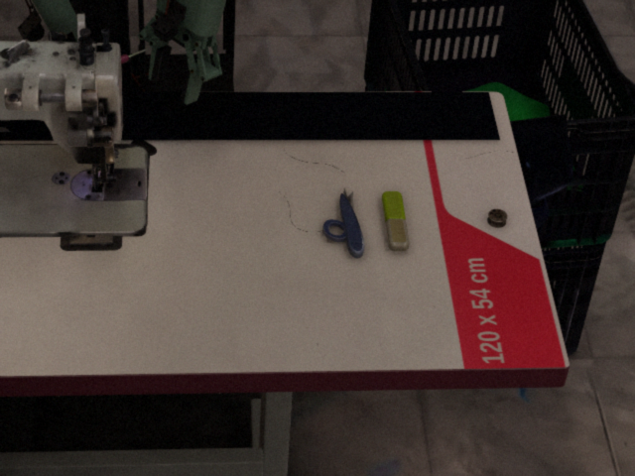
What depth does the camera see the spot at pixel (67, 113) at (cm)?
Answer:
About 180 centimeters from the camera.
Guess how far the white sewing machine near (91, 107) is from the lens. Answer in cm.
Answer:
Roughly 179 centimeters.
camera to the blue thread snips near (349, 235) distance pls
Answer in cm.
Answer:
Close to 188 centimeters.
Of the long dark fabric strip near (384, 115) and the black plastic basket near (535, 24), which is a longer way from the camera?
Answer:
The black plastic basket lies farther out.
The spot at pixel (211, 117) is less than 510 centimeters from camera, true? (yes/no)
Answer:
yes
